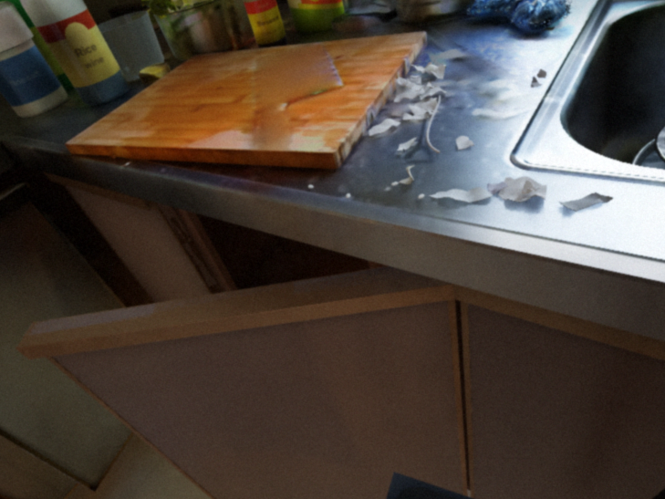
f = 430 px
Is point (187, 2) in excess of 60 in from the lens?
No
Depth estimate for the wooden cutting board at (275, 109), please. Measure in inches. A rough figure will do. Tell me briefly.
Looks like 19 in.
Do you think the cooking wine bottle at (98, 70) or the blue scrubber at (535, 8) is closer to the camera? Tell me briefly.
The blue scrubber.
Please report how much more distance separates the camera from point (152, 210) than from point (176, 323). Measure in inches. A rough figure will do. Tell me briefly.
Just about 9 in.
What's the distance from my viewpoint to the salt tub at (5, 67) (inches)? A rough figure will do. Tell me briefly.
Maybe 27 in.
Estimate, in the real 3D scene, the distance from the wooden cutting board at (275, 109) to the salt tub at (5, 67). Measure in inches. A rough figure will do. Tell me briefly.
Close to 20 in.
